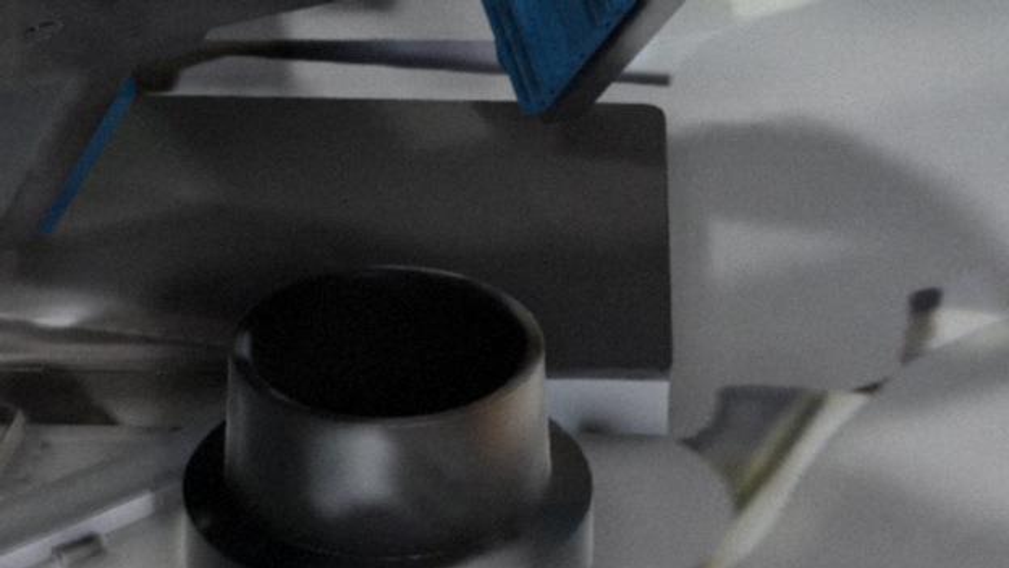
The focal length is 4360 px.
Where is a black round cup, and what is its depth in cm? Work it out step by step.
Pixel: (435, 523)
Endpoints: (186, 468), (590, 468)
Size in pixels = 590 - 186 = 404 px
Real size ≈ 4.7 cm
Distance from the camera = focal length · real size / size in pixels = 4360 · 4.7 / 404 = 50.7 cm
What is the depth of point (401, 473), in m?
0.49
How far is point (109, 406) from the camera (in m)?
0.54
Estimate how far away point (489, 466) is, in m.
0.49
